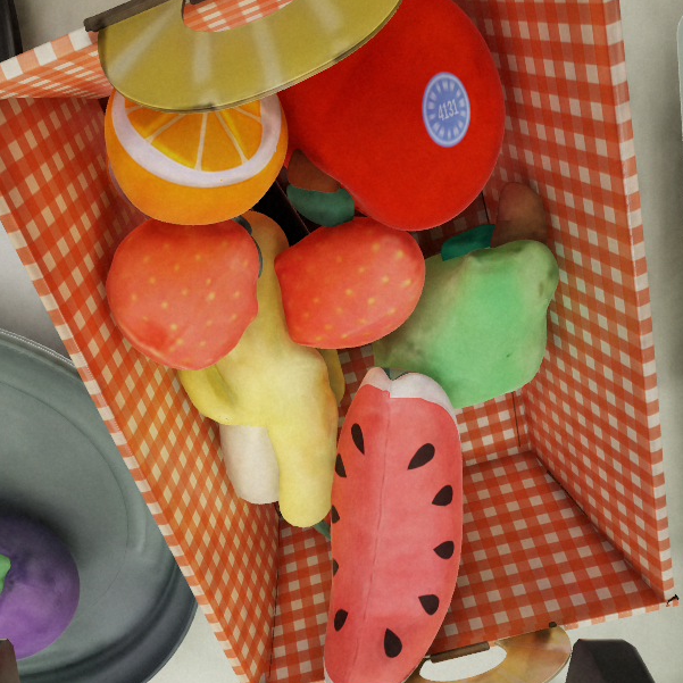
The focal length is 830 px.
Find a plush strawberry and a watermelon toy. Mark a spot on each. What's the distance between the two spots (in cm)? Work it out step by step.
Plush strawberry: pixel (318, 276), depth ≈ 28.8 cm
Watermelon toy: pixel (404, 525), depth ≈ 31.2 cm
Offset across the image ≈ 9.5 cm
Depth offset = 31.2 − 28.8 = 2.4 cm
Straight-line distance = √(offset across the image² + depth offset²) = √(9.5² + 2.4²) = 9.8 cm
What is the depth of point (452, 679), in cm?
49.5
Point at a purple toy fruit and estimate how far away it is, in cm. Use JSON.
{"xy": [22, 590], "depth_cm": 37.4}
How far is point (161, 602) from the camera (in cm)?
43.9
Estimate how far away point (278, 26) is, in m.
0.202
